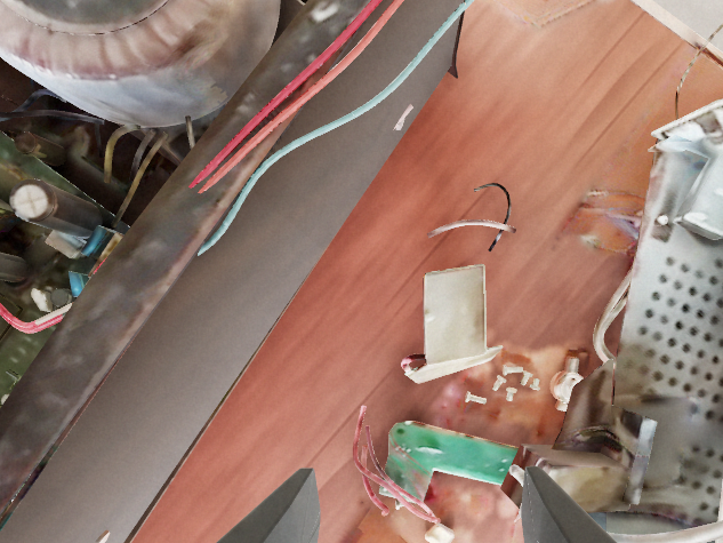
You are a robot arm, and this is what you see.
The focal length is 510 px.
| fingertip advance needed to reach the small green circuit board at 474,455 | 4.7 in. |
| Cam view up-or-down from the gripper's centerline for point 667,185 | Up. |
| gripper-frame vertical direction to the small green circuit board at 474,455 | Down. |
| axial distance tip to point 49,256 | 4.9 in. |
